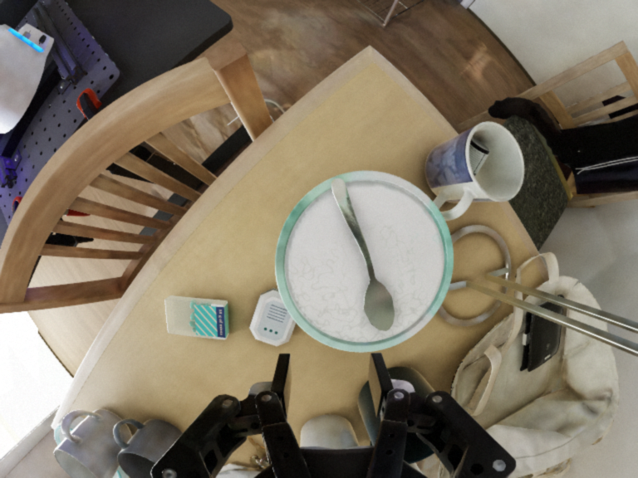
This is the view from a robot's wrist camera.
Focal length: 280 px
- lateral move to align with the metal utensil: 5.0 centimeters right
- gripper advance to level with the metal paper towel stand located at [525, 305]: 4.1 centimeters
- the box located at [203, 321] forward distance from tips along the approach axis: 10.8 centimeters
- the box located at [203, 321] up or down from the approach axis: down
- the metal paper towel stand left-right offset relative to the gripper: 18.6 centimeters right
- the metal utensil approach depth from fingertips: 6.9 centimeters
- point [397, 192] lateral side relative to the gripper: right
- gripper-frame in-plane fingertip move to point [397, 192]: 6.1 centimeters right, 10.4 centimeters up
